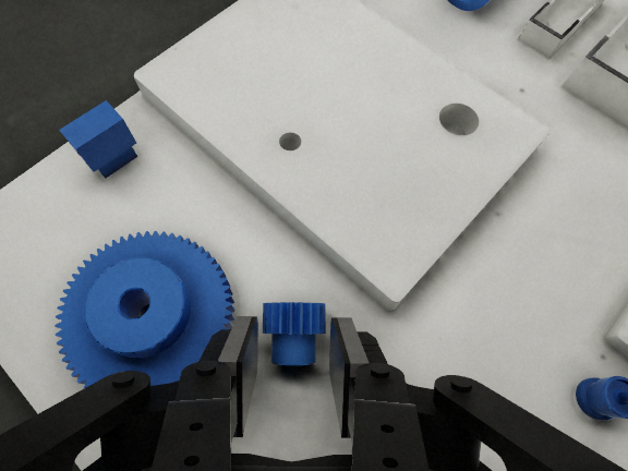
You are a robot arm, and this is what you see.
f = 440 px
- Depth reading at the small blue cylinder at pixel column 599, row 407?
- The estimated depth of the small blue cylinder at pixel column 599, row 407 from the camera is 15.1 centimeters.
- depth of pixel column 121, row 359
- In this image, the depth of pixel column 121, row 359 is roughly 15.0 centimeters.
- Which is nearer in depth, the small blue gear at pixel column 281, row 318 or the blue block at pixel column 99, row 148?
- Comparing the small blue gear at pixel column 281, row 318 and the blue block at pixel column 99, row 148, the smaller distance from the camera belongs to the small blue gear.
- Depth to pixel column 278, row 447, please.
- Pixel column 278, row 447 has a depth from the camera of 15.1 centimeters.
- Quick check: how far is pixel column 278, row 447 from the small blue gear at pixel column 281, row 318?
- As the crow flies, pixel column 278, row 447 to the small blue gear at pixel column 281, row 318 is 4.5 centimeters.
